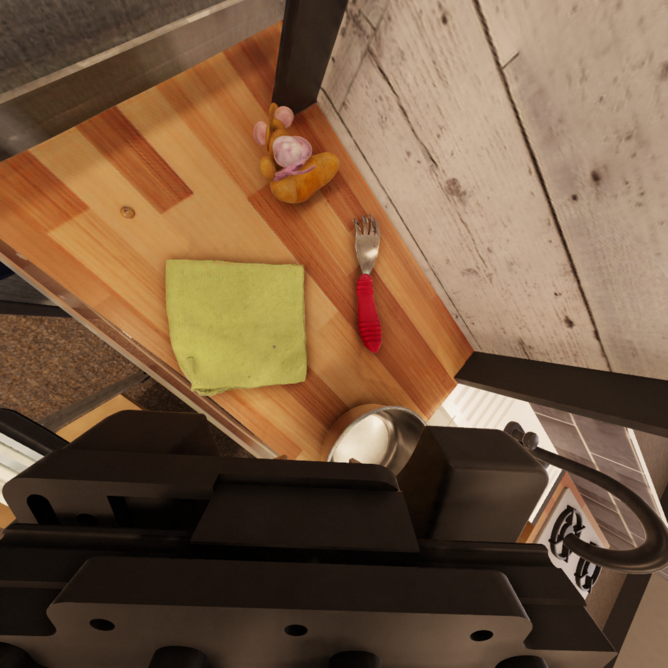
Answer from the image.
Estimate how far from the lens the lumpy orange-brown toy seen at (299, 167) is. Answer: 0.163 metres
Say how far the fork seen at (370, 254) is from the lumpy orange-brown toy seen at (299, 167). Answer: 0.090 metres
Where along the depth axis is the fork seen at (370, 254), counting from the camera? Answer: 0.211 metres
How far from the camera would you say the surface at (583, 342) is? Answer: 0.180 metres
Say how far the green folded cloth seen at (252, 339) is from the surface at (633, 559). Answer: 0.401 metres
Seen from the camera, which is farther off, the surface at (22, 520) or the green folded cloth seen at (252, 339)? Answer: The green folded cloth seen at (252, 339)
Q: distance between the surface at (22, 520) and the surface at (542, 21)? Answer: 0.221 metres
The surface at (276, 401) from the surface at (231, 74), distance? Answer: 0.269 metres
